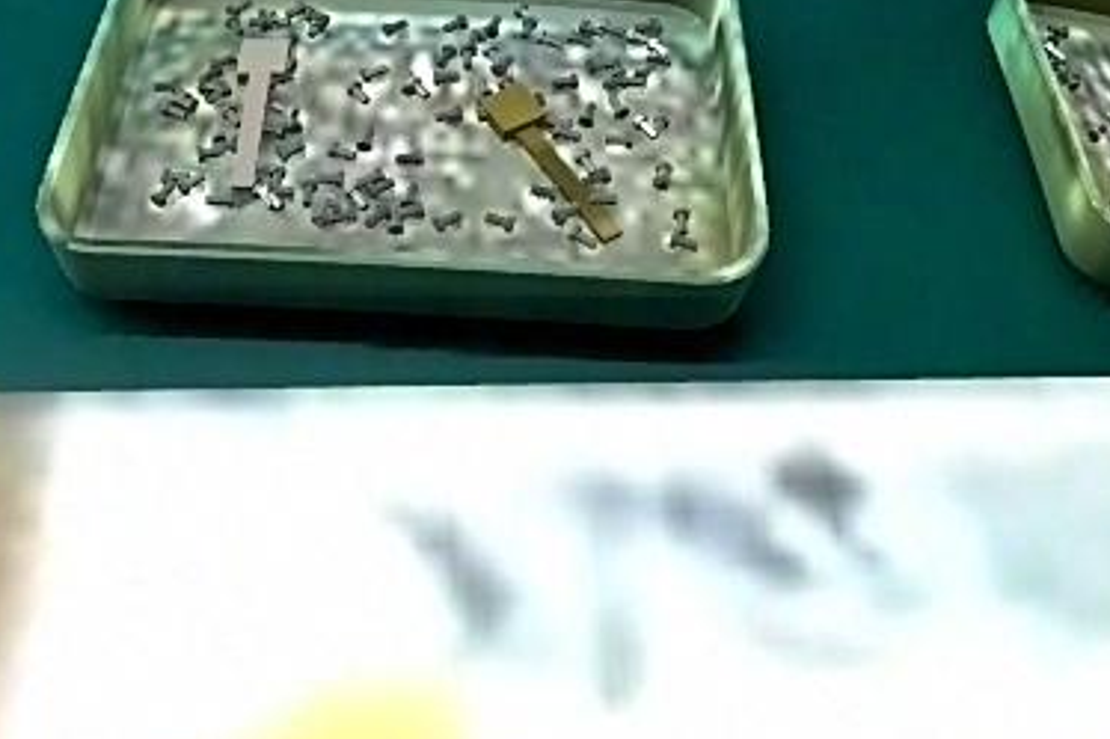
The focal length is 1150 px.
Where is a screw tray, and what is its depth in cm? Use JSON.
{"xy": [381, 158], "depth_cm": 15.1}
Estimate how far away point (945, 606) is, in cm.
8.7
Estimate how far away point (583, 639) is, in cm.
8.4
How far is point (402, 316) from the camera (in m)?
0.14
